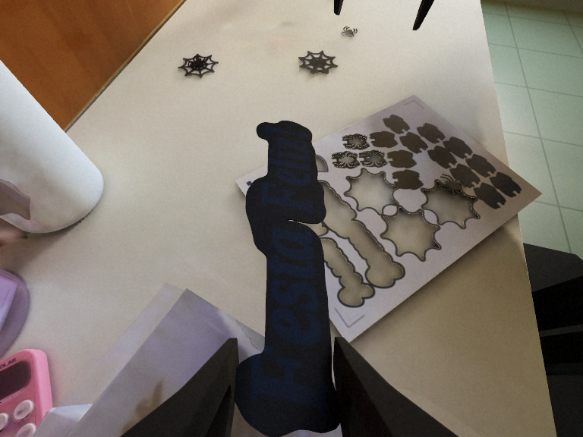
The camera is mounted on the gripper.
From the lens, the spot at pixel 227,383 is about 83 mm away.
From the lens, the spot at pixel 572,371 is about 537 mm away.
From the lens, the spot at pixel 226,413 is about 85 mm away.
From the lens, the spot at pixel 569,429 is about 619 mm away.
From the lens, the spot at pixel 267,128 is about 157 mm away.
From the lens, the spot at pixel 222,391 is about 78 mm away.
The range from the camera to the spot at pixel 416,161 is 347 mm.
